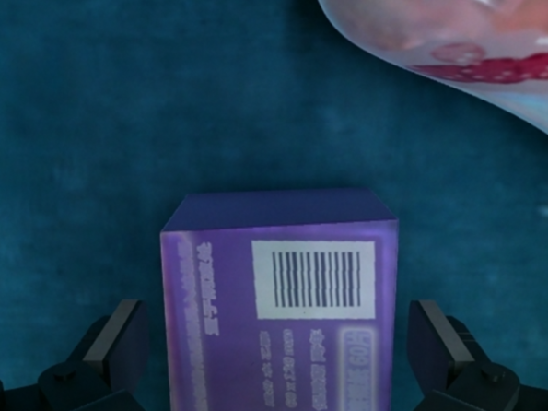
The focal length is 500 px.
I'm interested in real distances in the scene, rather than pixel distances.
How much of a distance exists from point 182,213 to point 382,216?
0.060m

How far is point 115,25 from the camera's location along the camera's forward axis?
0.544 ft

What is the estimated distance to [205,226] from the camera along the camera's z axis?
5.56 inches

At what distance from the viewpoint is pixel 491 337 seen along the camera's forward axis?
0.195m

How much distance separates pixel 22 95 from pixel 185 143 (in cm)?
5.8

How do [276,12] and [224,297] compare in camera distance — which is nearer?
[224,297]

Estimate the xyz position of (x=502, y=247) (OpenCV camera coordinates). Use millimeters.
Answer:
(84, 15, 185)

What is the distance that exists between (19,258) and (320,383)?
0.394ft

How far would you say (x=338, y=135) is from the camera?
0.573ft

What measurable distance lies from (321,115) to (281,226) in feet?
0.173

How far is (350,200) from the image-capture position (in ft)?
0.526

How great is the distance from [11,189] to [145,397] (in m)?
0.096

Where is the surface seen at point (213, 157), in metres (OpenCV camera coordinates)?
(-0.021, -0.017, 0.177)

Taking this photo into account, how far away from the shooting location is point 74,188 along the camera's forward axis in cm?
18.1

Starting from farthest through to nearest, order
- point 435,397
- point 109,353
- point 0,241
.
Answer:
1. point 0,241
2. point 109,353
3. point 435,397

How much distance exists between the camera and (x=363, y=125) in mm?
174

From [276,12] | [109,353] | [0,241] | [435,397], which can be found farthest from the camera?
[0,241]

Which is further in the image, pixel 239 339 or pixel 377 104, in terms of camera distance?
pixel 377 104

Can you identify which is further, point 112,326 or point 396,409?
point 396,409

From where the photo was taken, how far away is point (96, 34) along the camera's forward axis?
0.546ft

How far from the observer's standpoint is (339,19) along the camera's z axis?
12.8 cm

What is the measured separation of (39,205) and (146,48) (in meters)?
0.070

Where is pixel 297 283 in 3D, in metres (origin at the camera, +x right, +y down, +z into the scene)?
(0.007, 0.022, 0.142)
